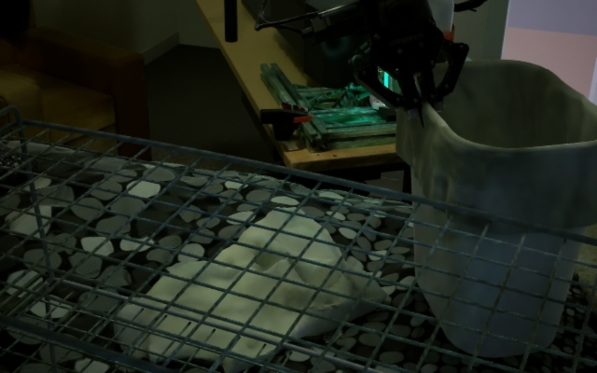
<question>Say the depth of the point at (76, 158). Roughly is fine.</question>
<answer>5 ft</answer>
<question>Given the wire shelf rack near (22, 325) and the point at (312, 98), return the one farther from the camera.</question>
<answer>The point at (312, 98)</answer>
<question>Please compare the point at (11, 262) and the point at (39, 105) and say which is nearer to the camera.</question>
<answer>The point at (11, 262)</answer>
